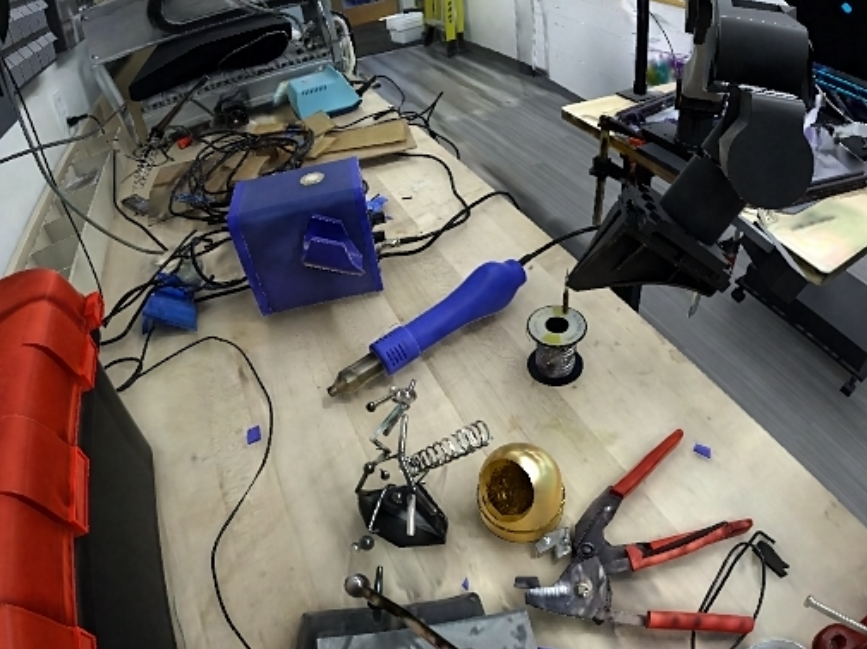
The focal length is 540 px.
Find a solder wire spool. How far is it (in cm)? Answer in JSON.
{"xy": [558, 328], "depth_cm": 50.5}
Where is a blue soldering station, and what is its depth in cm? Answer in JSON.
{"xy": [328, 236], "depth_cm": 53.9}
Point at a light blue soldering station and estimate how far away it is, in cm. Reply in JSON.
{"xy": [325, 84], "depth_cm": 104.8}
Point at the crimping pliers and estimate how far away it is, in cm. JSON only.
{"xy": [588, 577], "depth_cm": 32.6}
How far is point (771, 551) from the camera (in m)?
0.340
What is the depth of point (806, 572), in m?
0.323
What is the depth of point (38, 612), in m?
0.151
